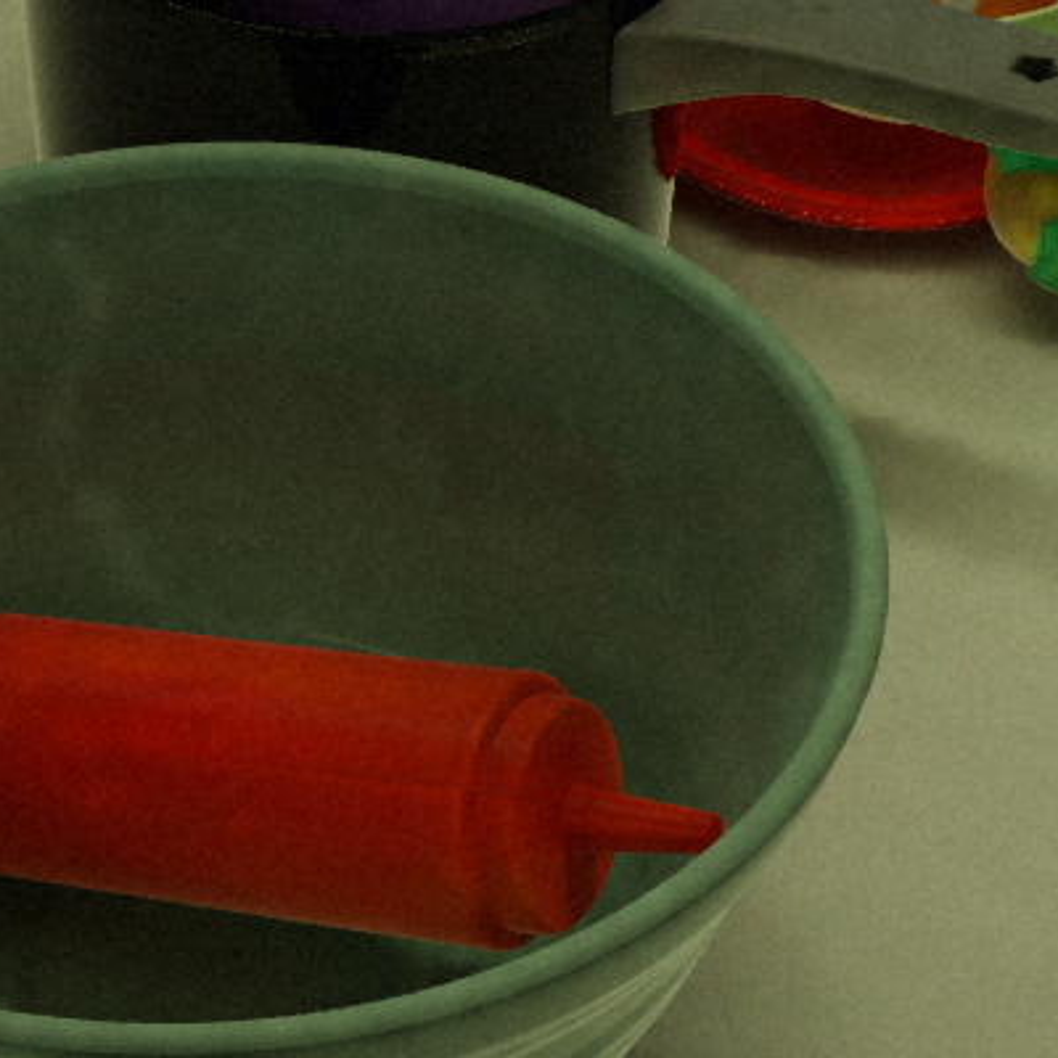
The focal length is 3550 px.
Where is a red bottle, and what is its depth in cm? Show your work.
Pixel: (474, 755)
Edge pixels: (295, 920), (333, 651)
Apparent span = √((333 - 295)² + (920 - 651)²) = 272 px
Real span ≈ 3.5 cm
Distance = focal length · real span / apparent span = 3550 · 3.5 / 272 = 45.7 cm
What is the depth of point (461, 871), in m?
0.43
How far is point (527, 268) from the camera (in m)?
0.49
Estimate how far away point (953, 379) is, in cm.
60.2
